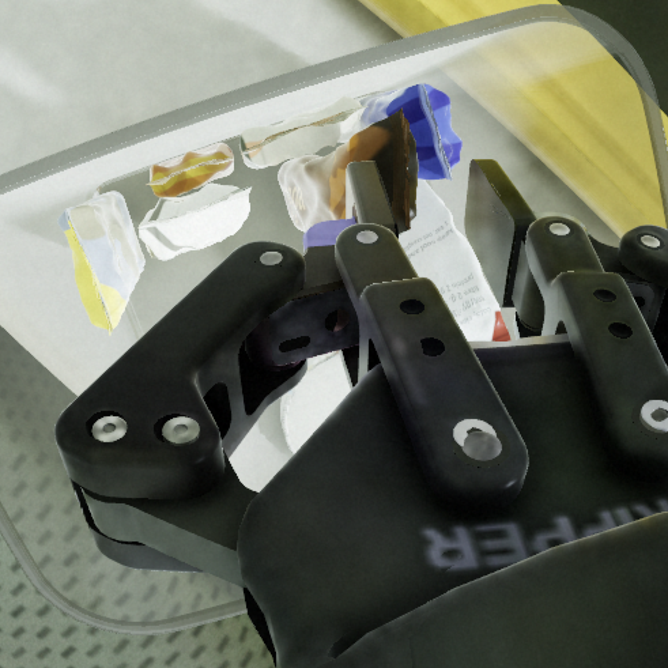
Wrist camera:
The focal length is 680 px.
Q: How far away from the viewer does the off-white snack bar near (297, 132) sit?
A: 19.2 cm
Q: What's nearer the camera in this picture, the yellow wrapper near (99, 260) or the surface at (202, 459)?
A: the surface at (202, 459)
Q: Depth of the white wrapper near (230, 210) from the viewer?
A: 18.0 cm
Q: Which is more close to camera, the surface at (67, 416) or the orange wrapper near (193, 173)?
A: the surface at (67, 416)
